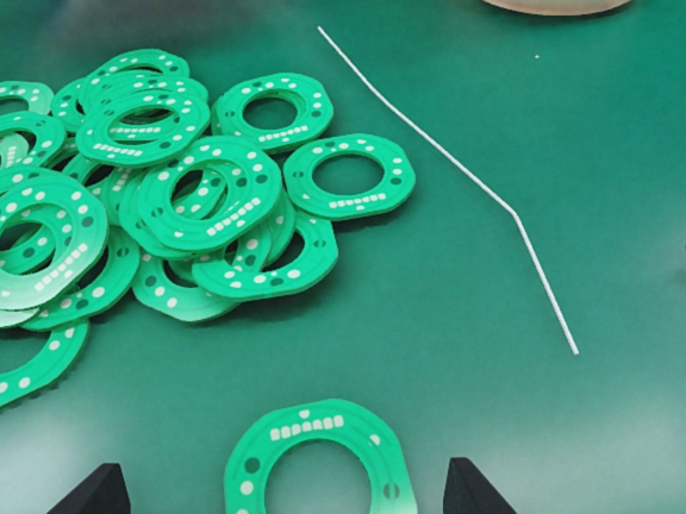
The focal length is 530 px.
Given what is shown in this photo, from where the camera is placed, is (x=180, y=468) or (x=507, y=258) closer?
(x=180, y=468)

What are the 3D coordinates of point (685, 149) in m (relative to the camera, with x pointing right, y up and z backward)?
(0.110, 0.035, -0.174)

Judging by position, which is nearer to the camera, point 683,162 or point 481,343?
point 481,343

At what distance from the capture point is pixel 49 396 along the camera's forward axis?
131mm

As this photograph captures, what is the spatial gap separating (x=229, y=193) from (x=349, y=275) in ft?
0.139

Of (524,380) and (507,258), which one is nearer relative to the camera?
(524,380)

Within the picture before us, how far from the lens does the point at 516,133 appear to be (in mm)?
182

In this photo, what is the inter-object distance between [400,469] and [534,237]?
78 millimetres

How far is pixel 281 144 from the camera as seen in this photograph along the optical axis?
0.578 ft

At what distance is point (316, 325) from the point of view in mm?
141

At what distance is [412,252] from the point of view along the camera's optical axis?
15.4 centimetres

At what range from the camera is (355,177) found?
0.173m

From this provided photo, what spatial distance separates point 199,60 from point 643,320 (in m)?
0.186

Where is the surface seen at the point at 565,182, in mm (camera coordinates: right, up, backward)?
(69, 23, -168)

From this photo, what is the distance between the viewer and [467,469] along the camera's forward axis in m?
0.089

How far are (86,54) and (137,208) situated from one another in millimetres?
118

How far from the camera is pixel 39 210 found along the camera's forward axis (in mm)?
152

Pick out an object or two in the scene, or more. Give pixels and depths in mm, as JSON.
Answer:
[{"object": "green ring circuit board", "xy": [334, 418], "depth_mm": 123}]
